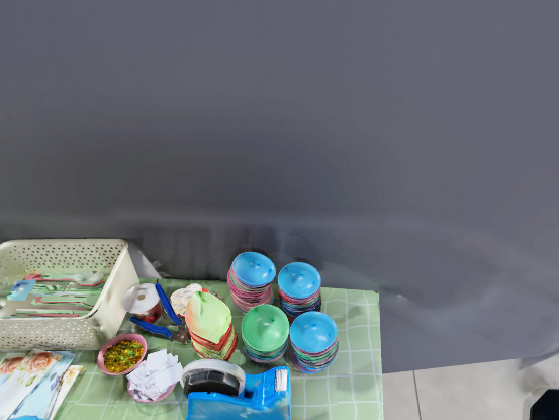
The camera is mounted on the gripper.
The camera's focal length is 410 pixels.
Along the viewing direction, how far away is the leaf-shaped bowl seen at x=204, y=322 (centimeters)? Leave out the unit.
69.7

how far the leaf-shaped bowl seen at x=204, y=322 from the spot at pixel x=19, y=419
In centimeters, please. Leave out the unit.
30.2

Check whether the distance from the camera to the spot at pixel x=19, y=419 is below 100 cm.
yes

